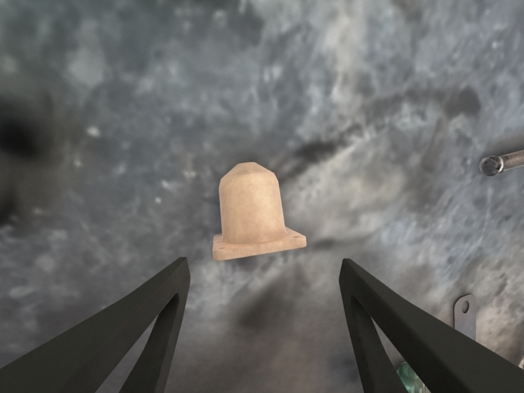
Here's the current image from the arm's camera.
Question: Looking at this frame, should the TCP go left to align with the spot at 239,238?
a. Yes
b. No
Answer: a. Yes

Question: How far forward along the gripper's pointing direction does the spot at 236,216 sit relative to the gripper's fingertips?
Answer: 12 millimetres

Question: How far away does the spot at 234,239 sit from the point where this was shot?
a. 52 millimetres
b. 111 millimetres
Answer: b. 111 millimetres

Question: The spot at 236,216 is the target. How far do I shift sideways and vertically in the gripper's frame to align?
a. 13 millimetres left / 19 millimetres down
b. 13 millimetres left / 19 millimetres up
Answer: b. 13 millimetres left / 19 millimetres up

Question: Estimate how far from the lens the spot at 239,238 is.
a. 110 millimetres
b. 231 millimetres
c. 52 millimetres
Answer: a. 110 millimetres

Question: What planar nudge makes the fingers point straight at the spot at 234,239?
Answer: 14 millimetres left / 10 millimetres up

